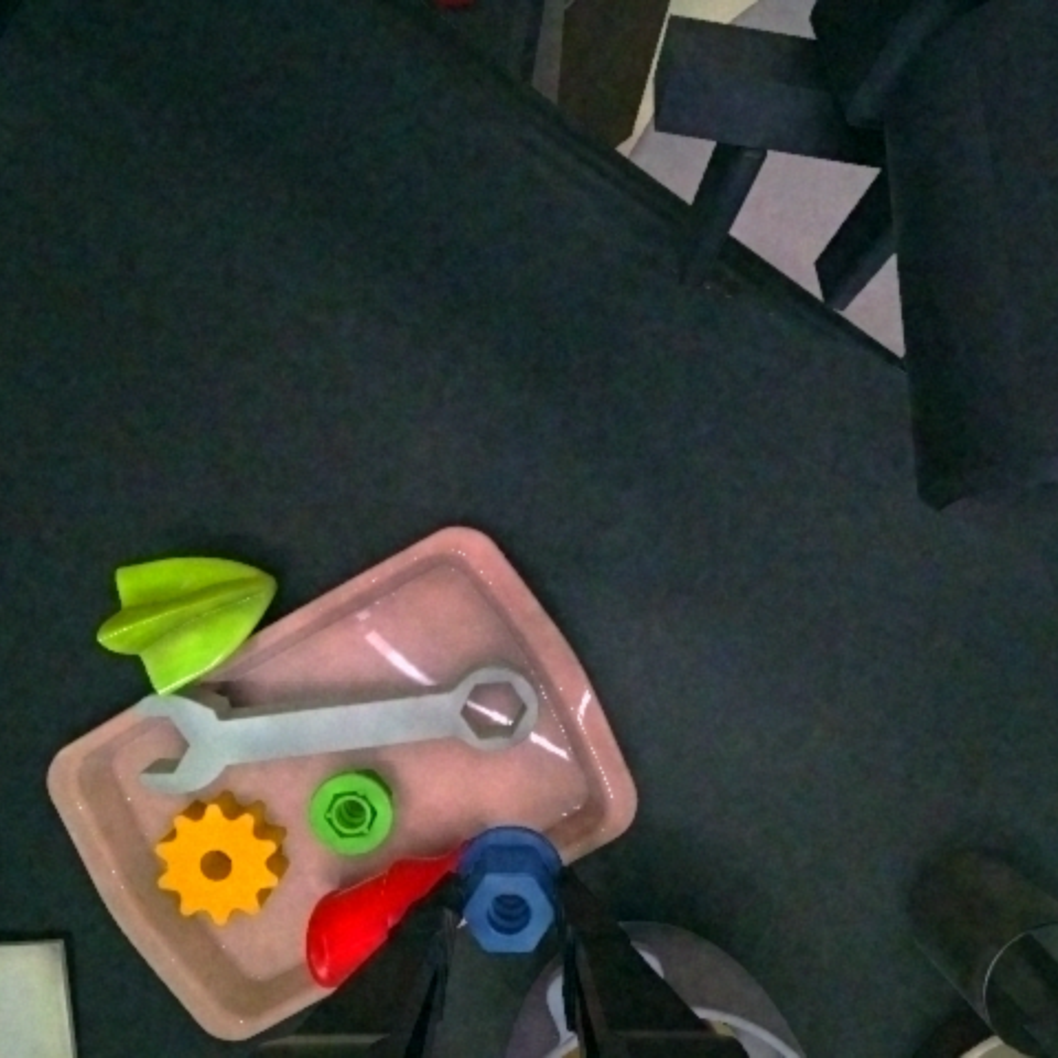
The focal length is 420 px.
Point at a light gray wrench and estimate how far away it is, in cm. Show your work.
Position in the image: (311, 719)
Endpoints: (185, 738), (537, 691)
Size in the image = √((537 - 185)² + (738 - 691)²) = 355 px
Actual size ≈ 14.1 cm
Depth = focal length × actual size / size in the image = 420 × 14.1 / 355 = 16.7 cm
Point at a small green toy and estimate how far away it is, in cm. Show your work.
Position in the image: (344, 829)
Endpoints: (346, 771), (356, 854)
Size in the image = √((356 - 346)² + (854 - 771)²) = 84 px
Actual size ≈ 3.6 cm
Depth = focal length × actual size / size in the image = 420 × 3.6 / 84 = 18.0 cm
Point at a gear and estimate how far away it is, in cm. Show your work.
Position in the image: (239, 829)
Endpoints: (174, 823), (271, 891)
Size in the image = √((271 - 174)² + (891 - 823)²) = 118 px
Actual size ≈ 5.1 cm
Depth = focal length × actual size / size in the image = 420 × 5.1 / 118 = 18.2 cm
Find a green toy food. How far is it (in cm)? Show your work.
Position in the image: (168, 598)
Endpoints: (135, 564), (233, 651)
Size in the image = √((233 - 135)² + (651 - 564)²) = 131 px
Actual size ≈ 4.9 cm
Depth = focal length × actual size / size in the image = 420 × 4.9 / 131 = 15.7 cm
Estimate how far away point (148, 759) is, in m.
0.187
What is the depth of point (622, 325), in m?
0.179
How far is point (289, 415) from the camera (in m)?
0.182
